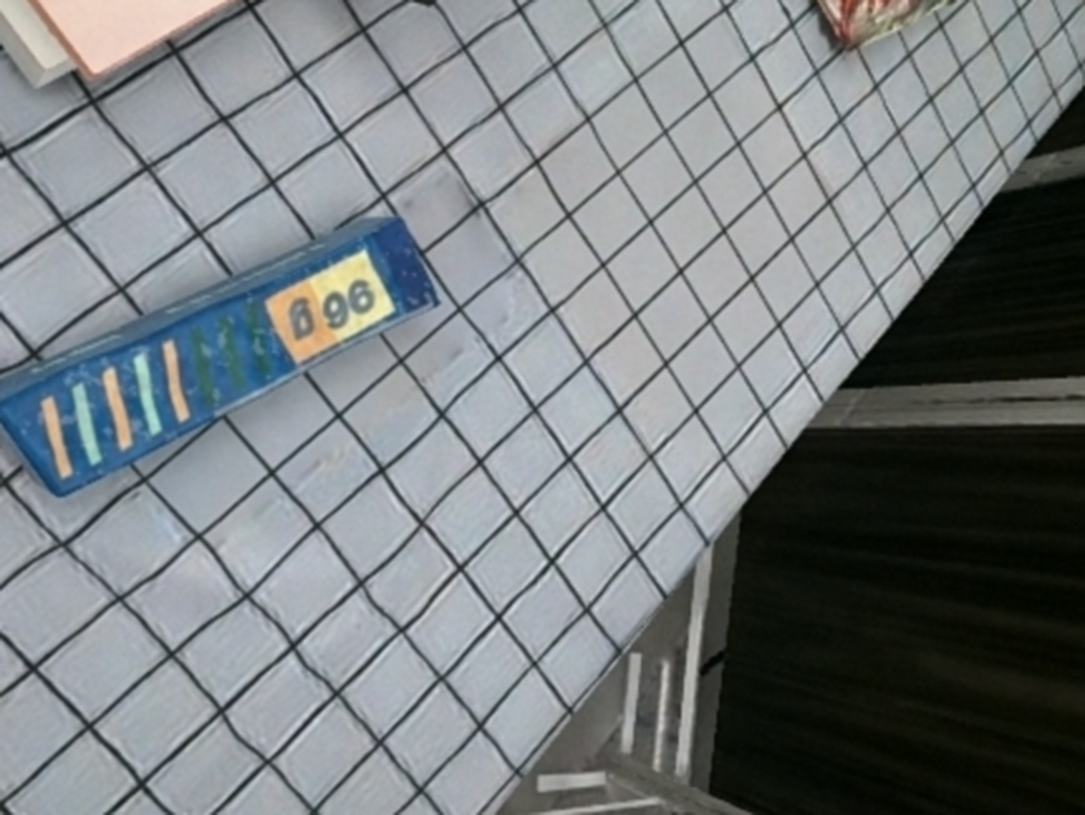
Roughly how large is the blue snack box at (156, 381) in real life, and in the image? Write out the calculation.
Real span ≈ 20.6 cm
Endpoints: (10, 447), (423, 263)
Apparent span = √((423 - 10)² + (447 - 263)²) = 452 px
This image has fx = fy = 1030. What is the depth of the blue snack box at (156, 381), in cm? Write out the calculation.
Distance from the camera = focal length · real span / apparent span = 1030 · 20.6 / 452 = 46.9 cm
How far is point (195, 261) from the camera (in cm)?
50.6
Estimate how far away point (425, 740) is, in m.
0.568
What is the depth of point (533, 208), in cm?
60.5
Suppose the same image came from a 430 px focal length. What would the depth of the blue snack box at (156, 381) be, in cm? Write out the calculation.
Distance from the camera = focal length · real span / apparent span = 430 · 20.6 / 452 = 19.6 cm
